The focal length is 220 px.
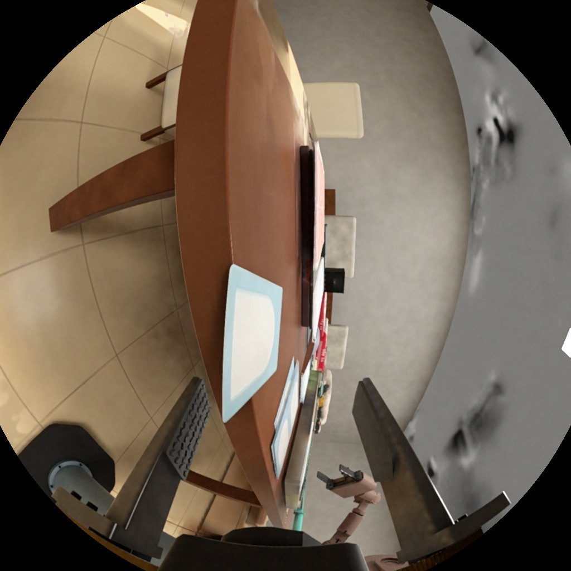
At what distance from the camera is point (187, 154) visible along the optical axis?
4.34 inches

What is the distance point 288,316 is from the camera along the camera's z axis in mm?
309

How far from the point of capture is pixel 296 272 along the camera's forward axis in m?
0.361

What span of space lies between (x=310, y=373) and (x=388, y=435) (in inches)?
25.88

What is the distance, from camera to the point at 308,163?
34.3cm

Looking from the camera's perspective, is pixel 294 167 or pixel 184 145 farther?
pixel 294 167

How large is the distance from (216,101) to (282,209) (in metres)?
0.158

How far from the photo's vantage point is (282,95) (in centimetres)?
20.8

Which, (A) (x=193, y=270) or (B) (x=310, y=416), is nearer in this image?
(A) (x=193, y=270)

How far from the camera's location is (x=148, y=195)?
278 mm

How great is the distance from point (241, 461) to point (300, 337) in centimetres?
27.9

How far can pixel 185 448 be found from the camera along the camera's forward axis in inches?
2.76

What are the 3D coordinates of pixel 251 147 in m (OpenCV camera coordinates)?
(-0.025, -0.102, 0.139)

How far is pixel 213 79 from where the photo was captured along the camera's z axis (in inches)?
3.51

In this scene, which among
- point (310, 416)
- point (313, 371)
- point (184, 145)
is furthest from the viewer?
point (313, 371)

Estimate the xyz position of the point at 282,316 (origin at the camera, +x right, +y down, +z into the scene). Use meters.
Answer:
(-0.003, 0.039, 0.276)

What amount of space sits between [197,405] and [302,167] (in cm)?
37.7
